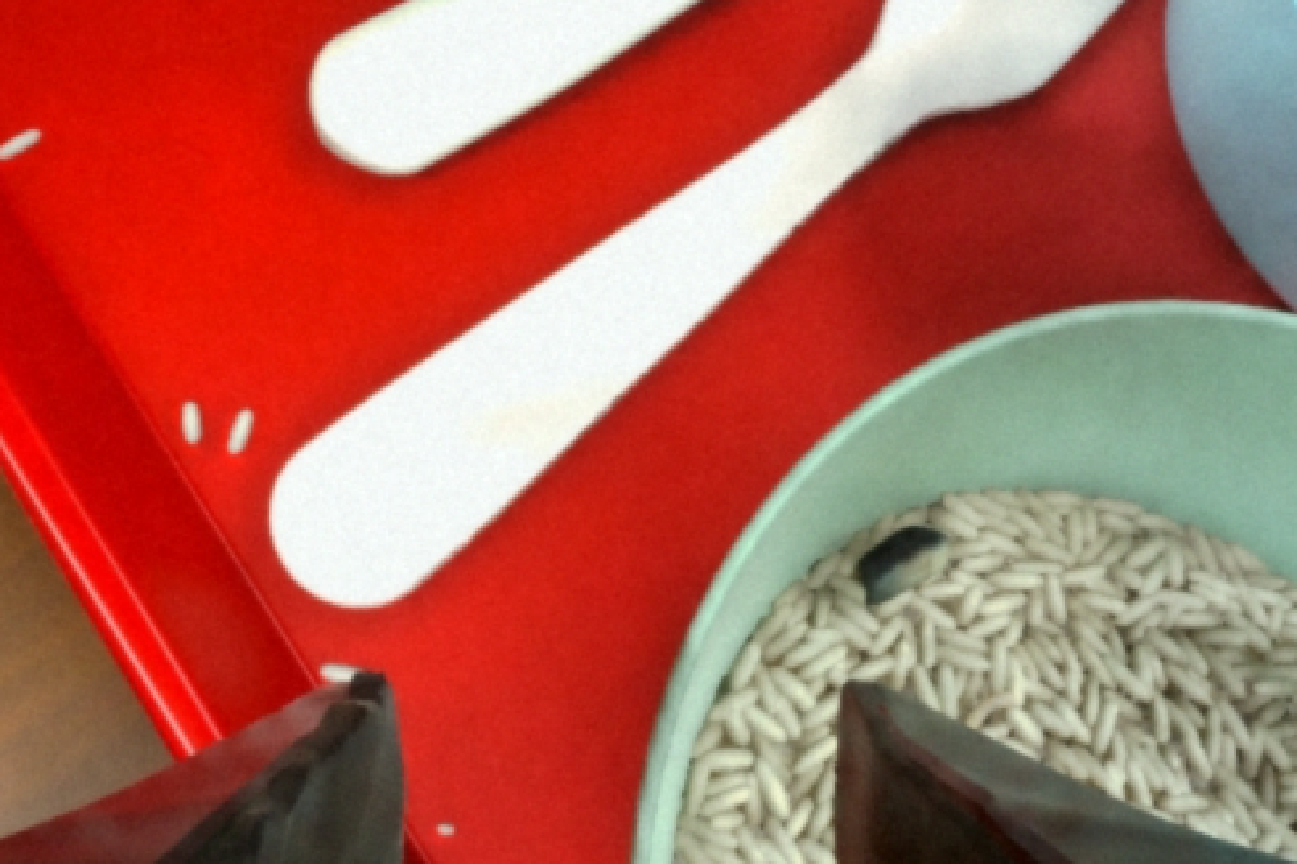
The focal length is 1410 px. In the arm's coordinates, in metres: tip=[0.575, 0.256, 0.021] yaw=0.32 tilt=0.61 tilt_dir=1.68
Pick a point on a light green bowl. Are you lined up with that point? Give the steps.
Light green bowl: at (1142, 379)
Going straight down, the gripper lands at: (510, 772)
Gap right in the picture ≈ 0.066 m
Gap up in the picture ≈ 0.041 m
Picture right, in the arm's axes = (cos(yaw), sin(yaw)) = (cos(0.32), sin(0.32)) = (0.949, 0.315)
Picture up, in the arm's axes = (-sin(yaw), cos(yaw)) = (-0.315, 0.949)
Move = gap right · picture right + gap up · picture up = 0.066 · (0.949, 0.315) + 0.041 · (-0.315, 0.949) = (0.050, 0.060) m
New position = tip + move = (0.575, 0.256) + (0.050, 0.060) = (0.625, 0.316) m
Distance to move = √(0.050² + 0.060²) = 0.078 m
Lined up (within 0.02 m)? 0.078 ≥ 0.02, so no
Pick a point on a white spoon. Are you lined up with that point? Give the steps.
White spoon: at (563, 25)
Going straight down, the gripper lands at: (510, 772)
Gap right in the picture ≈ 0.005 m
Gap up in the picture ≈ 0.095 m
Picture right, in the arm's axes = (cos(yaw), sin(yaw)) = (cos(0.32), sin(0.32)) = (0.949, 0.315)
Picture up, in the arm's axes = (-sin(yaw), cos(yaw)) = (-0.315, 0.949)
Move = gap right · picture right + gap up · picture up = 0.005 · (0.949, 0.315) + 0.095 · (-0.315, 0.949) = (-0.025, 0.092) m
New position = tip + move = (0.575, 0.256) + (-0.025, 0.092) = (0.550, 0.348) m
Distance to move = √((-0.025)² + 0.092²) = 0.095 m
Lined up (within 0.02 m)? 0.095 ≥ 0.02, so no
